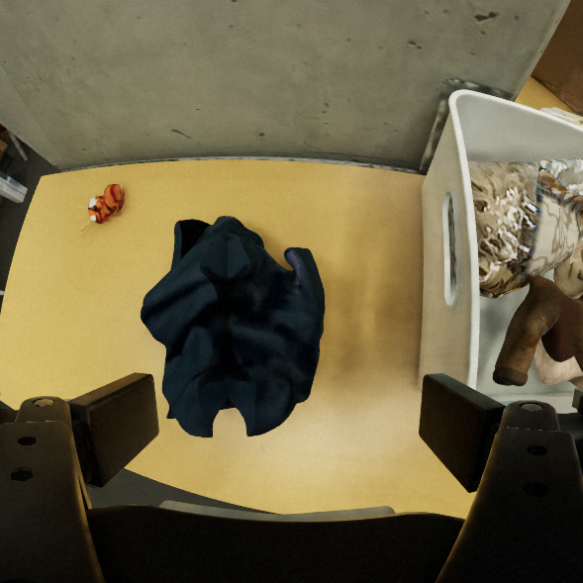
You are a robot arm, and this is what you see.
**Question:** Tell me the distance from the viewpoint to the brown plush moose at 557,315. (Unit: cm)
**Answer:** 23 centimeters.

**Question:** Distance of the spot at 101,430 from the lens? (Unit: cm)
**Answer:** 6 centimeters.

**Question:** Guess how far the dark blue cloth at 217,281 is from the lens. (Unit: cm)
**Answer:** 27 centimeters.

**Question:** What's the range from the camera to the spot at 456,203? (Unit: cm)
**Answer:** 23 centimeters.

**Question:** Tell me the distance between the camera and the spot at 407,404. (Unit: cm)
**Answer:** 32 centimeters.

**Question:** What is the depth separation between the spot at 35,516 and the spot at 74,250, the farther of the two? (Unit: cm)
**Answer:** 41 centimeters.

**Question:** What's the distance to the spot at 302,107 from the camera position? (Unit: cm)
**Answer:** 31 centimeters.

